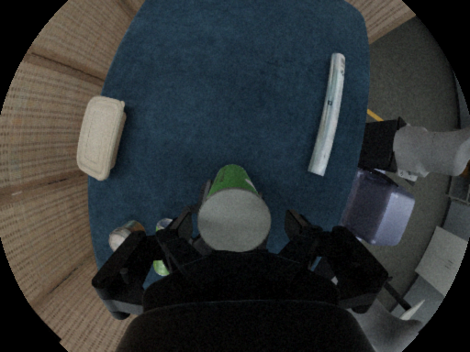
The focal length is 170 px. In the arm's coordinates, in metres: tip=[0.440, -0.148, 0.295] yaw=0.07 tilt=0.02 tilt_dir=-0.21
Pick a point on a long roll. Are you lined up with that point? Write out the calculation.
Long roll: at (325, 127)
Spot straight below the gripper: (235, 179)
Gap right in the picture ≈ 0.188 m
Gap up in the picture ≈ 0.107 m
Picture right, in the arm's axes = (cos(yaw), sin(yaw)) = (cos(0.07), sin(0.07)) = (0.998, 0.070)
Picture up, in the arm's axes = (-sin(yaw), cos(yaw)) = (-0.070, 0.998)
Move = gap right · picture right + gap up · picture up = 0.188 · (0.998, 0.070) + 0.107 · (-0.070, 0.998) = (0.180, 0.120) m
Goal = tip + move = (0.440, -0.148) + (0.180, 0.120) = (0.620, -0.028) m
Length of the move = √(0.180² + 0.120²) = 0.216 m
Lined up (within 0.02 m)? 0.216 ≥ 0.02, so no
